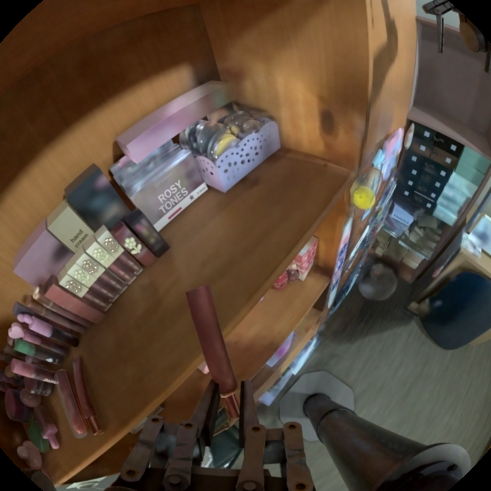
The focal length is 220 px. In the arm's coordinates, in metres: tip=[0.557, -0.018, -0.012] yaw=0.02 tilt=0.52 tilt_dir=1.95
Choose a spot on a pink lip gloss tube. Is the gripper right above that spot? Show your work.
Pink lip gloss tube: pixel (201, 306)
Spot straight below the gripper: (232, 391)
Offset right in the image ≈ -0.024 m
Offset up in the image ≈ 0.073 m
Image right, in the arm's axes = (cos(yaw), sin(yaw)) = (cos(0.02), sin(0.02)) = (1.000, 0.020)
Image up, in the arm's axes = (-sin(yaw), cos(yaw)) = (-0.020, 1.000)
Move = offset right · image right + offset up · image up = -0.024 · (1.000, 0.020) + 0.073 · (-0.020, 1.000) = (-0.025, 0.073) m
New position = tip + move = (0.557, -0.018) + (-0.025, 0.073) = (0.532, 0.055) m
Length of the move = √((-0.025)² + 0.073²) = 0.077 m
Lined up (within 0.02 m)? 0.077 ≥ 0.02, so no
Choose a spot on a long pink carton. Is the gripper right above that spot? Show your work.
Long pink carton: pixel (160, 134)
Spot straight below the gripper: (232, 391)
Offset right in the image ≈ -0.109 m
Offset up in the image ≈ 0.322 m
Image right, in the arm's axes = (cos(yaw), sin(yaw)) = (cos(0.02), sin(0.02)) = (1.000, 0.020)
Image up, in the arm's axes = (-sin(yaw), cos(yaw)) = (-0.020, 1.000)
Move = offset right · image right + offset up · image up = -0.109 · (1.000, 0.020) + 0.322 · (-0.020, 1.000) = (-0.115, 0.320) m
New position = tip + move = (0.557, -0.018) + (-0.115, 0.320) = (0.442, 0.302) m
Length of the move = √((-0.115)² + 0.320²) = 0.340 m
Lined up (within 0.02 m)? 0.340 ≥ 0.02, so no
